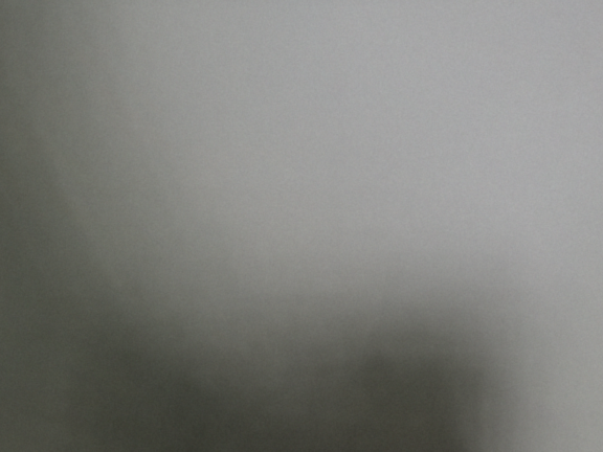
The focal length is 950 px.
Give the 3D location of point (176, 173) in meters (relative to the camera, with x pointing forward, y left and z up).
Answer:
(0.102, 0.013, 0.006)

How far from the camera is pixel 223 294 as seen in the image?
106mm

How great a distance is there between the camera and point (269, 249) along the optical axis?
0.10 metres

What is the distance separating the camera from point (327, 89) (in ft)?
0.33

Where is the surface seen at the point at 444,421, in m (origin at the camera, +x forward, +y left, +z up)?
(0.112, -0.017, -0.023)

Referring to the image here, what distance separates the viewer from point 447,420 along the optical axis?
0.368ft

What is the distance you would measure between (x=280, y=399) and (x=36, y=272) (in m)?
0.03

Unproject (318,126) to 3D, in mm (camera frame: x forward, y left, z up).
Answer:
(101, -2, 11)

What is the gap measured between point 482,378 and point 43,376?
0.05m

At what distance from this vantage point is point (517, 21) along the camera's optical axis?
9.8cm

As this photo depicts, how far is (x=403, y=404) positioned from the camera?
111mm

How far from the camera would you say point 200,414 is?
0.11 m

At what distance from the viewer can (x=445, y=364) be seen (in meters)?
0.11

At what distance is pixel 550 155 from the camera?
10.2cm

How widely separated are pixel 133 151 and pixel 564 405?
5.8 centimetres

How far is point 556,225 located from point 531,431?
26 millimetres
